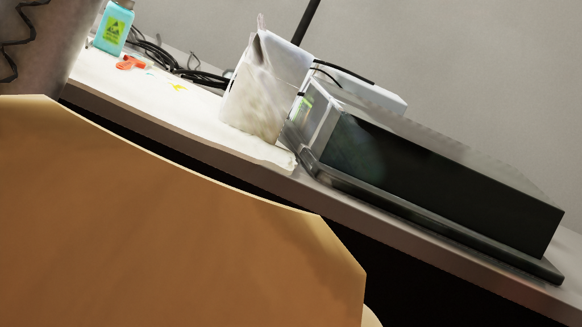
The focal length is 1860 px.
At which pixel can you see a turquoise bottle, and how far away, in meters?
[116, 37], 2.906 meters

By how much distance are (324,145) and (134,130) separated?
1.053 feet

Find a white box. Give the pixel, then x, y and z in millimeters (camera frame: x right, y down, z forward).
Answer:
(273, 56), at (-26, -160, 2774)

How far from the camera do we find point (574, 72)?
137.87 inches

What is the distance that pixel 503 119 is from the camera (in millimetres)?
3508

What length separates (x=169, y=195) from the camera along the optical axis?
153.3 centimetres

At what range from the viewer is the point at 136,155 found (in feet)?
4.993

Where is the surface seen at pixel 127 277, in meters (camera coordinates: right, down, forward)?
(-0.138, 0.096, 1.562)

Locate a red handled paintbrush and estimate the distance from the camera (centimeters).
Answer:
[134, 62], 290.7 centimeters

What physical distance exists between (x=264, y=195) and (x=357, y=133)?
594 millimetres

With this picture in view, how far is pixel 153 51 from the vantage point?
3076 mm

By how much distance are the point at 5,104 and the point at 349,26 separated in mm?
1948

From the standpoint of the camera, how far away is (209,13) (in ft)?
11.217

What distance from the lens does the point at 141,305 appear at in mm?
1574

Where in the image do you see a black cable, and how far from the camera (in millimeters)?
[323, 63], 3113 millimeters

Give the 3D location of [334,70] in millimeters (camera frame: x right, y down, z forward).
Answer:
(73, -158, 3135)

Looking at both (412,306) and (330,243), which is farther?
(412,306)

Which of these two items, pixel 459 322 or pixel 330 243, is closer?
pixel 330 243

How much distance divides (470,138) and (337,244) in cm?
192.9

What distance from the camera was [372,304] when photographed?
3.371m

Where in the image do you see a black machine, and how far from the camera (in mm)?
[506,204], 2801 mm

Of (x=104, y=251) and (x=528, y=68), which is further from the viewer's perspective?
(x=528, y=68)
